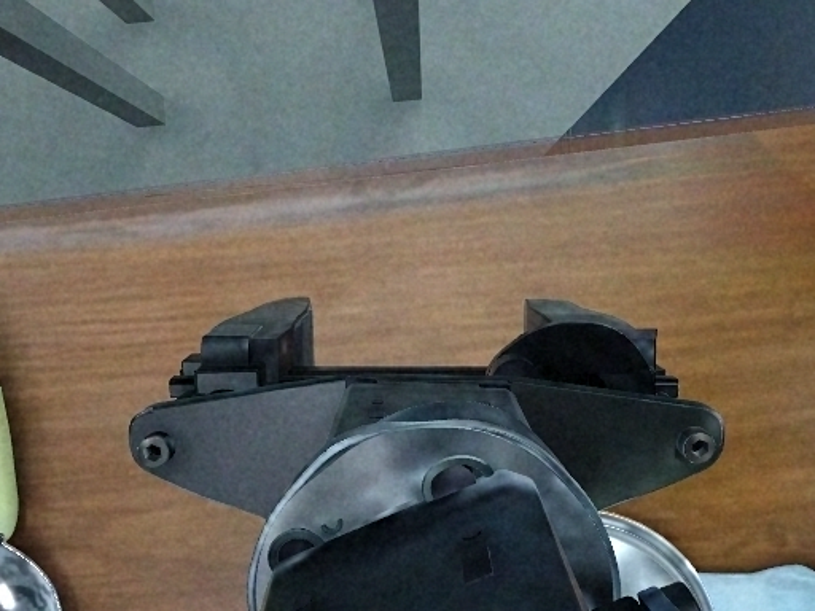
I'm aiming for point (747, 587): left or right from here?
right

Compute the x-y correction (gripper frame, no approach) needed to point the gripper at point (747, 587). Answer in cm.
11.3 centimeters right, 9.7 centimeters down

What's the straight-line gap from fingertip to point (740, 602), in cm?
approximately 15.6 centimeters

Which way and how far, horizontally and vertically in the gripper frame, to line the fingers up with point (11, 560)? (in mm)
141 millimeters left, 91 millimeters down

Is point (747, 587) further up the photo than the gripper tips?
no

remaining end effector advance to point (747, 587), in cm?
approximately 4.1 centimeters

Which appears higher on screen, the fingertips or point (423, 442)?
the fingertips

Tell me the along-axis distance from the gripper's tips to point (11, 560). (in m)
approximately 0.048 meters

